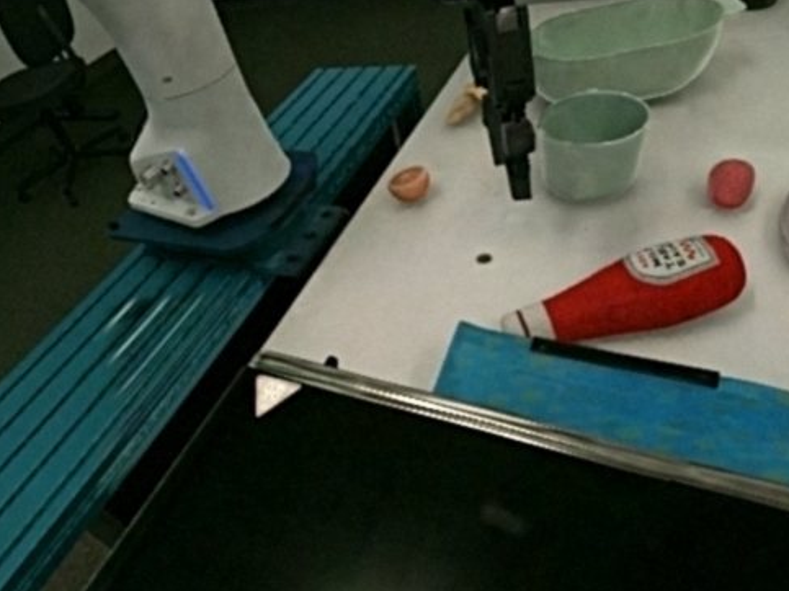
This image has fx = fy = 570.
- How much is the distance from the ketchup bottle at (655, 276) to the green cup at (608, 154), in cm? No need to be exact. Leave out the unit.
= 20
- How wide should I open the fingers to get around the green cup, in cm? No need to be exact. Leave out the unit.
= 11
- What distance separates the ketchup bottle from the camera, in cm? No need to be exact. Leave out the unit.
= 50
